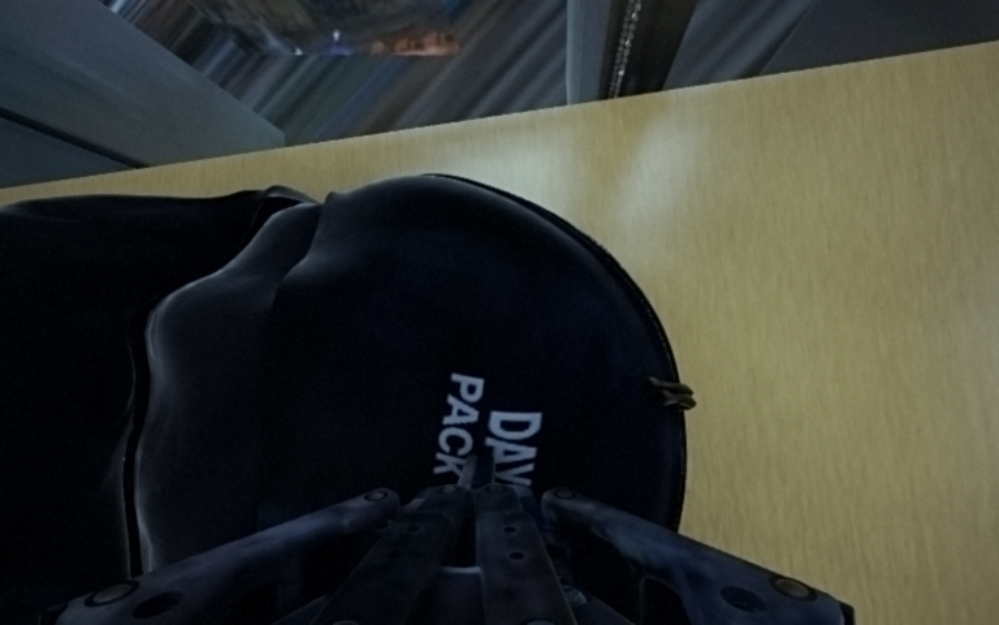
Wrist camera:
The TCP, moving up or down in the tool frame to center on pixel column 68, row 544, needs to go 6.2 centimetres down.
The sideways and vertical offset from the gripper's axis to pixel column 211, row 499 is 12.9 centimetres left and 2.1 centimetres down.
Compared with the jaws, pixel column 900, row 314 is off to the right.
Measured along the approach axis, the fingertips are short of pixel column 68, row 544 by 7.2 centimetres.
For the fingertips to be even with pixel column 211, row 499, the arm must advance 3.2 centimetres.
Pixel column 900, row 314 lies at roughly 26.5 centimetres from the camera.
The side offset from the fingertips to pixel column 68, row 544 works out to 23.8 centimetres left.
